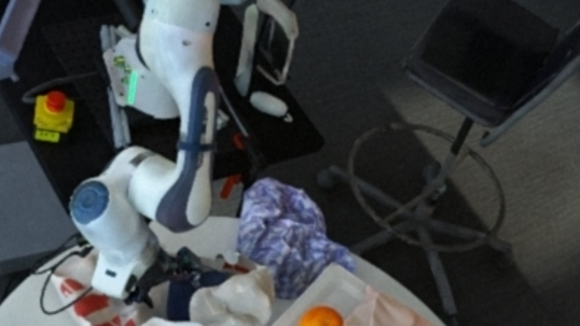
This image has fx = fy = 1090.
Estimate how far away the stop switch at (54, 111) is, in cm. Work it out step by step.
Real span ≈ 10.5 cm
Edges: (50, 142), (57, 91)
Apparent span = √((57 - 50)² + (142 - 91)²) = 51 px
Depth = focal length × real span / apparent span = 1090 × 10.5 / 51 = 224.4 cm
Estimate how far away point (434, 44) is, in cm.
287.3
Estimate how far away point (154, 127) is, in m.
2.27
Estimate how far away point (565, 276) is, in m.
3.41
